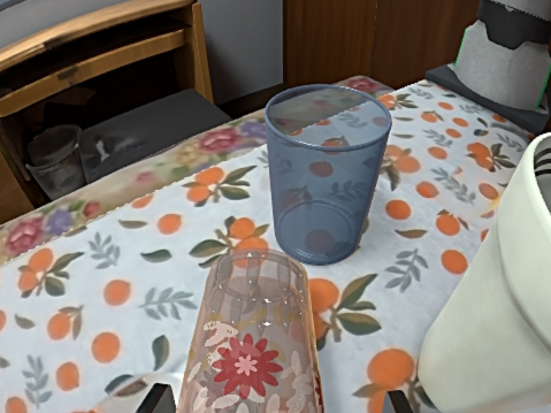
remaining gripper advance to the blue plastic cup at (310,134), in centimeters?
9.7 centimeters.
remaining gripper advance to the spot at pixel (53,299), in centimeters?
5.2 centimeters.
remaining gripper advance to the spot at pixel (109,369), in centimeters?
2.4 centimeters.
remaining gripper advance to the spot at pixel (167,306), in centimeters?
6.2 centimeters.
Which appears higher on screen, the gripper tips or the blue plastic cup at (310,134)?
The blue plastic cup at (310,134).
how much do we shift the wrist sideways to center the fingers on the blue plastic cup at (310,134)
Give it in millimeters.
Right: 17 millimeters.
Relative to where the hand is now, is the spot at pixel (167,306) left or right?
Left.
